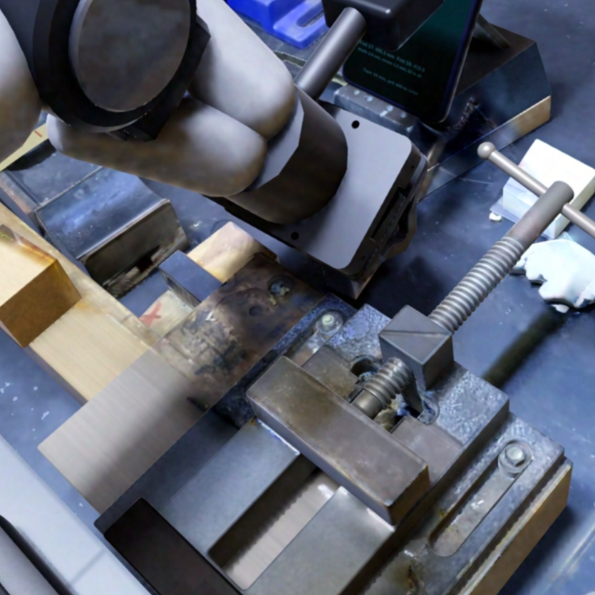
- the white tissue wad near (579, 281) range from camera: 0.451 metres
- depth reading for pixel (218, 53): 0.329 metres
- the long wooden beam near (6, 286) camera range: 0.436 metres
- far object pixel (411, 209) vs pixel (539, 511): pixel (411, 209)
